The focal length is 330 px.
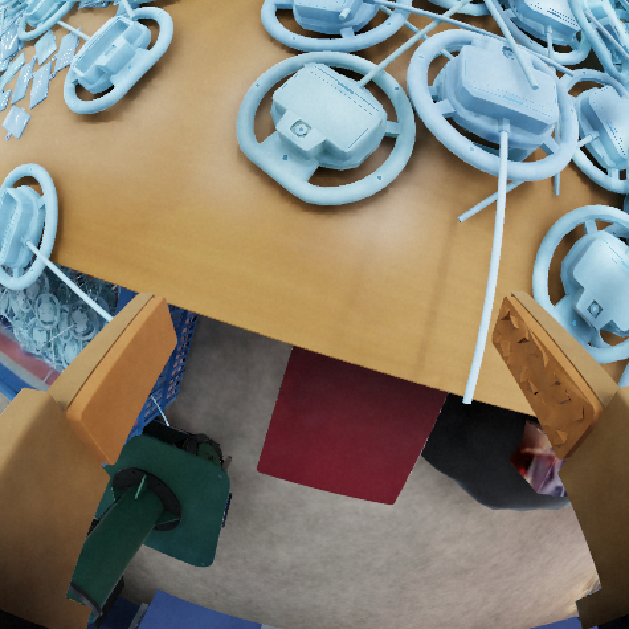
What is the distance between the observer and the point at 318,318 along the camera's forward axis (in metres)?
0.193

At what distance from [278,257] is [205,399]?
94.2 cm

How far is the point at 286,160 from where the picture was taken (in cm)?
16.9

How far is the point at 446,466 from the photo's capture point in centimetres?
82.2

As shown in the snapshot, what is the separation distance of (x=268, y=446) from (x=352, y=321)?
1.444 ft

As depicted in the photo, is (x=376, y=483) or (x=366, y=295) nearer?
(x=366, y=295)

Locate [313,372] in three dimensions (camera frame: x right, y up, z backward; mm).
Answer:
(-2, -95, -528)

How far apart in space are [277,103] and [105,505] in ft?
4.050

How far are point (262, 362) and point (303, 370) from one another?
48.3 centimetres

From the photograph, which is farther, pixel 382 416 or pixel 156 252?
pixel 382 416

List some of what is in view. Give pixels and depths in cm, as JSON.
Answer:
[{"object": "blue plastic wheel", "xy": [592, 266], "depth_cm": 14.6}, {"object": "blue wheel housing", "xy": [19, 224], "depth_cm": 16.8}]

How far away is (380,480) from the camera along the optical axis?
1.808 feet

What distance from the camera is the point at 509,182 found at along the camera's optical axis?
176mm

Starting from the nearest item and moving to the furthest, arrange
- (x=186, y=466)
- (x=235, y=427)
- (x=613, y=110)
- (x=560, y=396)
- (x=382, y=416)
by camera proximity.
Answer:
1. (x=560, y=396)
2. (x=613, y=110)
3. (x=382, y=416)
4. (x=186, y=466)
5. (x=235, y=427)

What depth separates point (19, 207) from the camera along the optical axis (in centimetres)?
16.3

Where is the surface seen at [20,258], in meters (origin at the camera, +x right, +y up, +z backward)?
(-0.232, 0.046, -0.182)

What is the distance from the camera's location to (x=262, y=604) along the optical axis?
3.812 ft

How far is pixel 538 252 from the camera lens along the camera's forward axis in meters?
0.177
